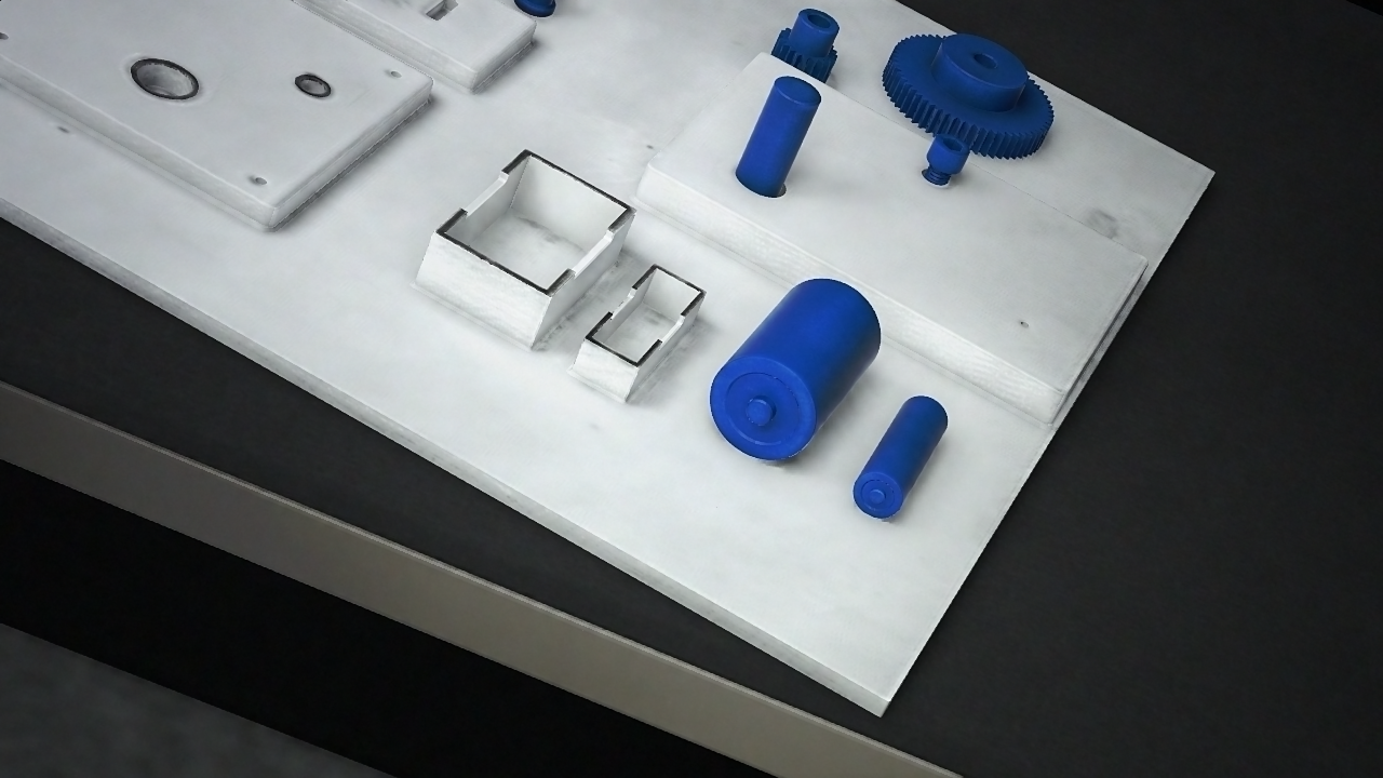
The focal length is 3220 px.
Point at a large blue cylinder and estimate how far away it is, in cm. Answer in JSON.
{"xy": [831, 331], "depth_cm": 94.0}
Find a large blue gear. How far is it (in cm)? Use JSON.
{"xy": [1002, 111], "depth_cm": 113.9}
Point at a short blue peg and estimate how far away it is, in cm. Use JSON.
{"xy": [771, 173], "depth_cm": 102.2}
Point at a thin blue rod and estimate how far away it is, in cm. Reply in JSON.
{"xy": [893, 463], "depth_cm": 93.0}
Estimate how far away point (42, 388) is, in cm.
85.3
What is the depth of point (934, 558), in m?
0.927
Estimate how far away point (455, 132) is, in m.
1.017
